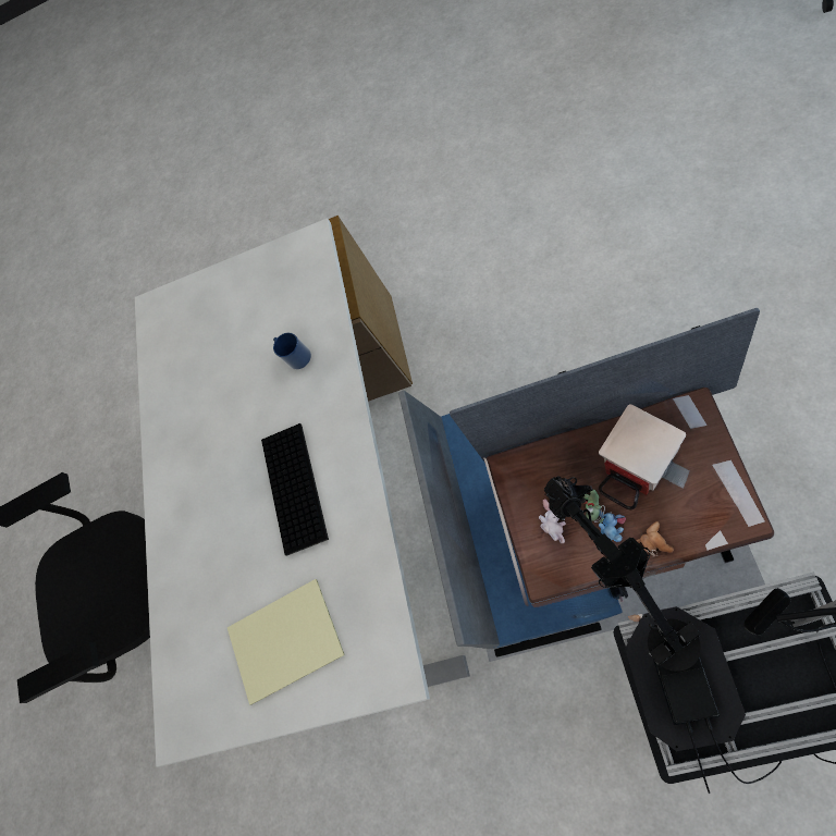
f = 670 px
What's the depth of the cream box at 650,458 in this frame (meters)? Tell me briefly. Looks like 1.58 m.
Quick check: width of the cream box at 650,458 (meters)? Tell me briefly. Best guess: 0.15 m.
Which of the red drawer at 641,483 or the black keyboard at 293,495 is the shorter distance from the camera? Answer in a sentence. The red drawer is the nearer one.
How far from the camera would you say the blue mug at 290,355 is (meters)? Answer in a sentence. That's 1.94 m.
